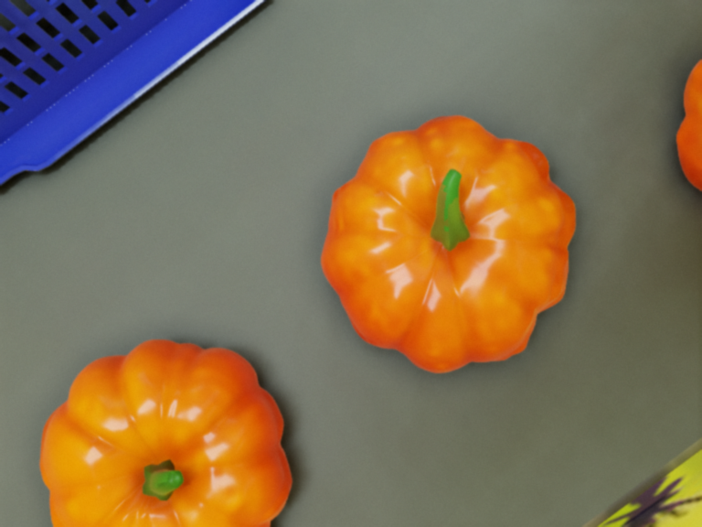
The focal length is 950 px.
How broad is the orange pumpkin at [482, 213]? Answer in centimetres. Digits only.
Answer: 8.2
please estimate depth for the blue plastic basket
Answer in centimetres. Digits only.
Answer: 34.7
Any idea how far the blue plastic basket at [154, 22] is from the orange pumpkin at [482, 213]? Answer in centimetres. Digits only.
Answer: 14.1
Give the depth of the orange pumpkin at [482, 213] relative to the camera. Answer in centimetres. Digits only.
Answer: 30.0
